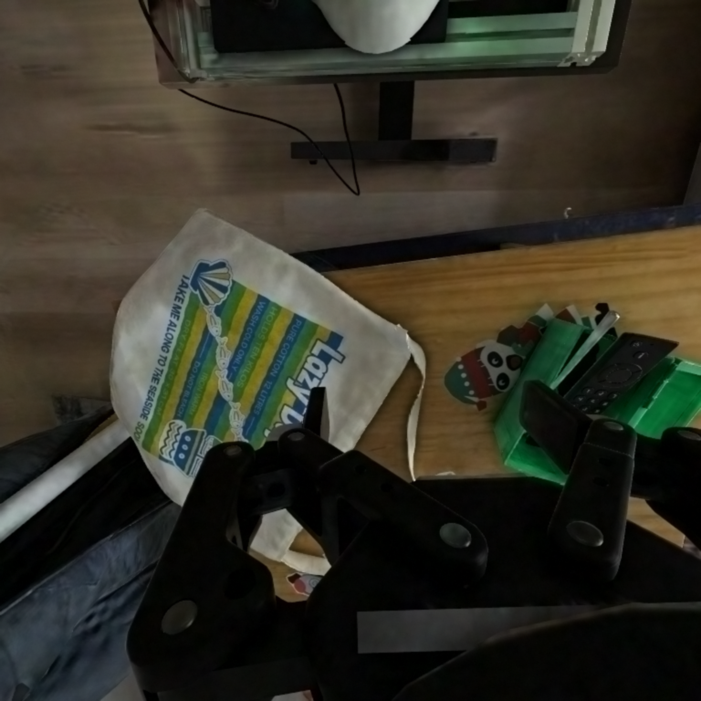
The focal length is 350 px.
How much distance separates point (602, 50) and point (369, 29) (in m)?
0.268

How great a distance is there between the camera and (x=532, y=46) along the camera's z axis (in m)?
0.408

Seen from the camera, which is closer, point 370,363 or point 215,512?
point 215,512

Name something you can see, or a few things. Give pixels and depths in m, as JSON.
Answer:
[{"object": "coat stand", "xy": [16, 512], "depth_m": 0.466}, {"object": "black remote", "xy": [617, 361], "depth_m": 0.269}, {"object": "teaspoon", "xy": [612, 314], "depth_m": 0.255}]

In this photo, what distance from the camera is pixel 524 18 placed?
1.316 ft

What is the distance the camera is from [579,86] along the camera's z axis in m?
1.036

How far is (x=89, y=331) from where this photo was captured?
1.489m

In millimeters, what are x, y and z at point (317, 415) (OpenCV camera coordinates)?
(-12, 24, 127)

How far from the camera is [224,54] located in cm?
44.7

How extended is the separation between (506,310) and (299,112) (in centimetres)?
113.4

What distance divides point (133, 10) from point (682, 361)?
1657mm

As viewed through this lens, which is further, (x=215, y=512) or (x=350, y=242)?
(x=350, y=242)

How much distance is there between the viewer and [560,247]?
313mm

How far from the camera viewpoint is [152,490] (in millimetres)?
826

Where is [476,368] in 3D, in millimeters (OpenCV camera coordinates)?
(128, 18, 358)

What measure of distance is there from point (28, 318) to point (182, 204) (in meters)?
0.886

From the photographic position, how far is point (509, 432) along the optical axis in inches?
13.14

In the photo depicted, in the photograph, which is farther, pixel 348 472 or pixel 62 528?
pixel 62 528
